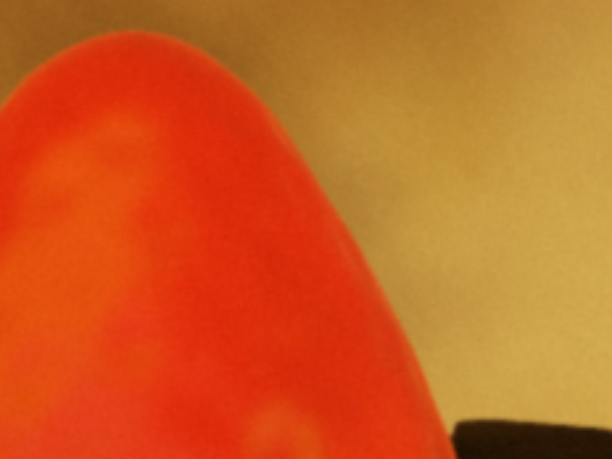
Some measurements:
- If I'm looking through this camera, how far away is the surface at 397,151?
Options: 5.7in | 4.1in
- 5.7in
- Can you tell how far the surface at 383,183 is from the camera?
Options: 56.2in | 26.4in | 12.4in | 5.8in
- 5.8in
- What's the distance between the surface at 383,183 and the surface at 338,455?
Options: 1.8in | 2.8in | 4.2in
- 1.8in
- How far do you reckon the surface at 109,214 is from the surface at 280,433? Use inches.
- 0.6in
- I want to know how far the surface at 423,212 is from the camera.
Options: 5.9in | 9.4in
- 5.9in
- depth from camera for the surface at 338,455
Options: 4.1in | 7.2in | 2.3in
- 4.1in
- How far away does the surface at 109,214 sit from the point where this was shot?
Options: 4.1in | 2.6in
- 4.1in
